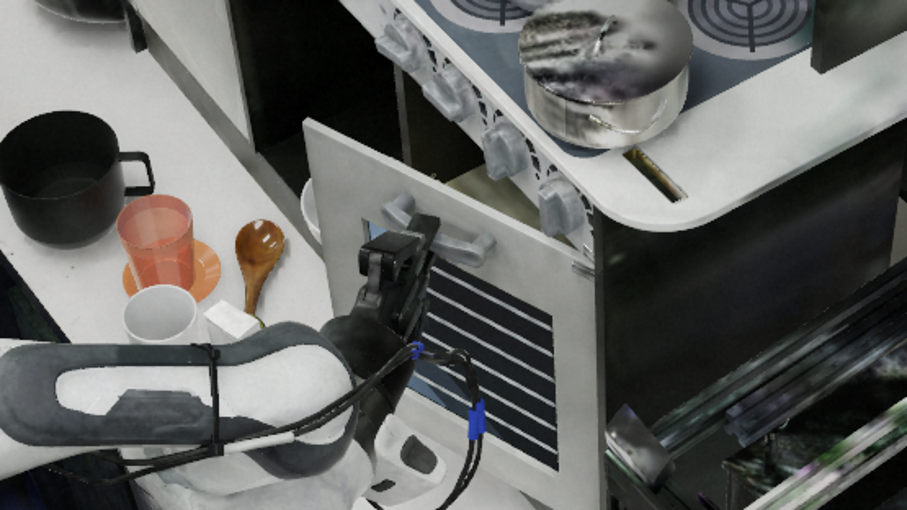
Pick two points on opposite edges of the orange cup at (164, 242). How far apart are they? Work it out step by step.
Actual span ≈ 7.1 cm
Endpoints: (121, 245), (194, 241)
Apparent span = sqrt((194 - 121)^2 + (245 - 241)^2) = 73 px
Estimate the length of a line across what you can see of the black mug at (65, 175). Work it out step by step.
Actual span ≈ 13.7 cm
Endpoints: (14, 223), (114, 131)
Apparent span = sqrt((114 - 14)^2 + (223 - 131)^2) = 136 px
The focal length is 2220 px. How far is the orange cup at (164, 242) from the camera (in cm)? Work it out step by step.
Depth = focal length * actual span / apparent span = 2220 * 7.1 / 73 = 215.9 cm
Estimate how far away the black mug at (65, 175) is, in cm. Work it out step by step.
Depth = focal length * actual span / apparent span = 2220 * 13.7 / 136 = 223.6 cm
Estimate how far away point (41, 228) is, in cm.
221.7
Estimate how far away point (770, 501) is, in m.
1.403
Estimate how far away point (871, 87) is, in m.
1.566
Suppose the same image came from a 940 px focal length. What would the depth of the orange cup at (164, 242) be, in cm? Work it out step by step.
Depth = focal length * actual span / apparent span = 940 * 7.1 / 73 = 91.4 cm
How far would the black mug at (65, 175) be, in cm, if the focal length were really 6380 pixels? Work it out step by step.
Depth = focal length * actual span / apparent span = 6380 * 13.7 / 136 = 642.7 cm
